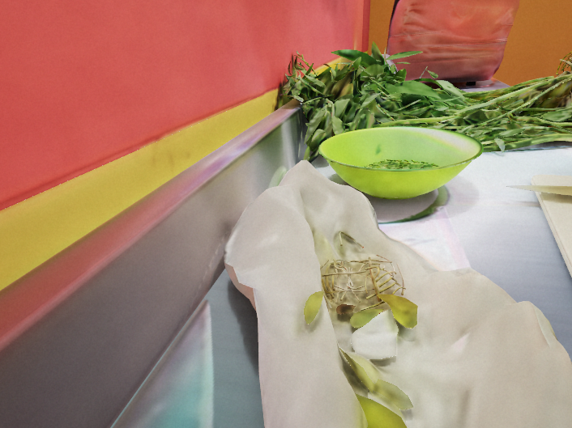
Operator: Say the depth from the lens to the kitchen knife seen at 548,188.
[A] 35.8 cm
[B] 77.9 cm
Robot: [A]
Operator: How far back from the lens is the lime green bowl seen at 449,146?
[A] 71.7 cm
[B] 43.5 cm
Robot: [B]
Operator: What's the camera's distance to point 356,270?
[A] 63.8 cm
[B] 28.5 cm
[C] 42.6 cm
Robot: [B]
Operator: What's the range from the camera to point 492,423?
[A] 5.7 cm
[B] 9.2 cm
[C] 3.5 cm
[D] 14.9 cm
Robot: [D]
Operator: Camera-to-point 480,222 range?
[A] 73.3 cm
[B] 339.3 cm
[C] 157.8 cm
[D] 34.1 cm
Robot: [D]
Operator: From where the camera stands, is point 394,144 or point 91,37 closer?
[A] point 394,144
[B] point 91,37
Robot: [B]
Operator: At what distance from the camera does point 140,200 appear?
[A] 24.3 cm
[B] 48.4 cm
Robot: [A]
